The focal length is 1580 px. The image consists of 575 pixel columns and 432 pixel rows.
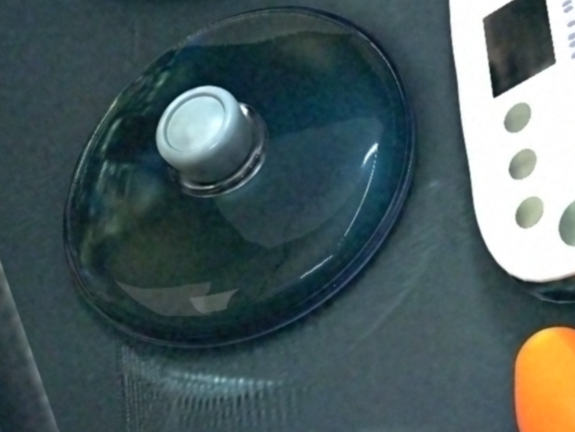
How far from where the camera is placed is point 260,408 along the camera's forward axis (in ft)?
1.41

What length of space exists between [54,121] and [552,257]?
0.20 metres

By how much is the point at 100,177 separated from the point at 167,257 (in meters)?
0.04

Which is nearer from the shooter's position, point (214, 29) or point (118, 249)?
point (118, 249)

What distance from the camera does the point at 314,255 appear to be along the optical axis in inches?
17.04

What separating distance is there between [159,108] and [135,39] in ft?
0.17

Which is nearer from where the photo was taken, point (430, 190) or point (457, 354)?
point (457, 354)

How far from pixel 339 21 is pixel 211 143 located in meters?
0.07

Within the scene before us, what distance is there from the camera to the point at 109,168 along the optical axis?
47.7 cm

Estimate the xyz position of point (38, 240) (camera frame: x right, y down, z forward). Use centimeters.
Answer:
(-7.8, 0.8, 49.6)

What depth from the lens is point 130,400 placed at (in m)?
0.45

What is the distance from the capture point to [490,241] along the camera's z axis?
1.300 ft

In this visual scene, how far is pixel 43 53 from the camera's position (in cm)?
54.0

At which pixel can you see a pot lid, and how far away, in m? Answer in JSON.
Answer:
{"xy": [309, 118], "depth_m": 0.453}

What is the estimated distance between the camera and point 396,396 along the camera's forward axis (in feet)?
1.35

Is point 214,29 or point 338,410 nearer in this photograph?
point 338,410

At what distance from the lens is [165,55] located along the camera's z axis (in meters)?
0.49

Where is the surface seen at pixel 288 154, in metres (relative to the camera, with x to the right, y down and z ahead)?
(0.000, -0.018, 0.450)
